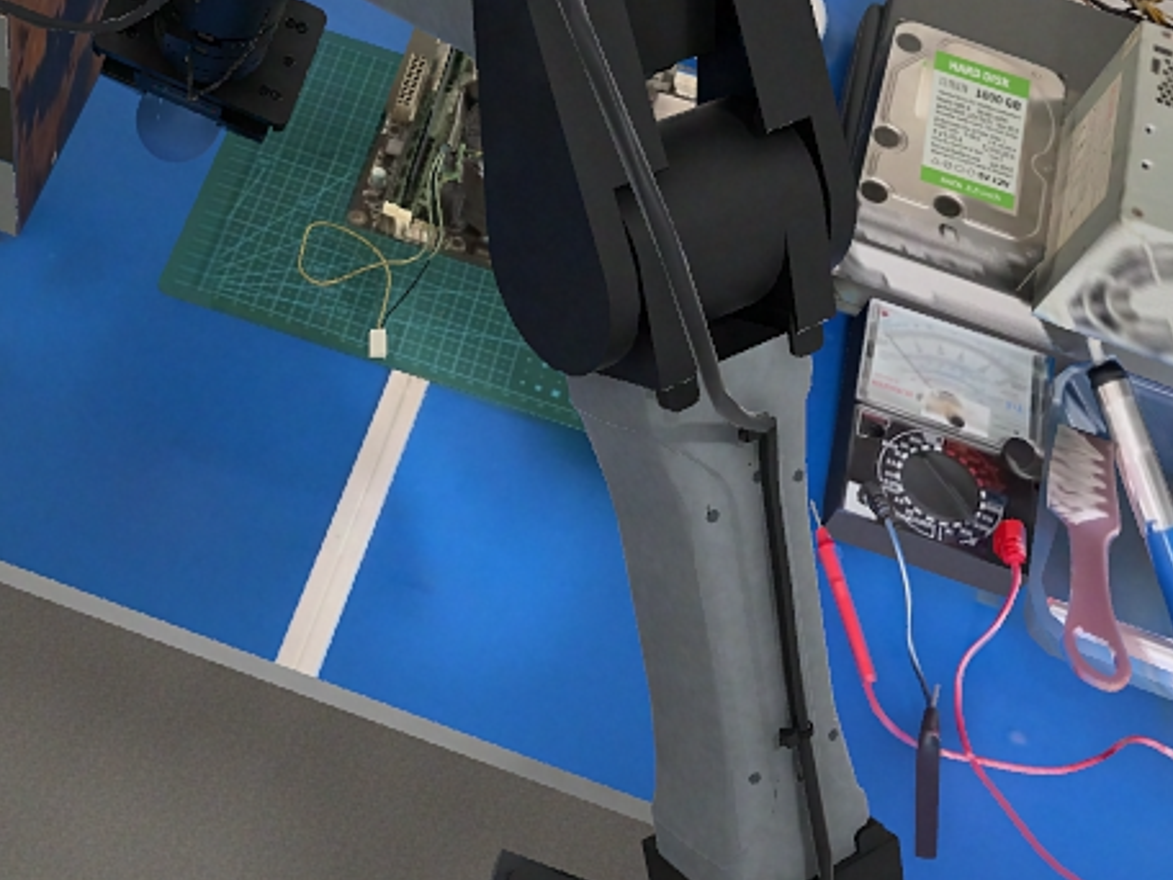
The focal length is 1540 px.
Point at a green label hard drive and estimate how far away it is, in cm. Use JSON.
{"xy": [981, 111], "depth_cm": 85.3}
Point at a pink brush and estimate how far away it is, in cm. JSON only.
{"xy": [1091, 485], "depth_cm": 79.0}
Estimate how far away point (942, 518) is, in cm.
78.1
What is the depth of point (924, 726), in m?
0.74
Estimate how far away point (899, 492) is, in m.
0.79
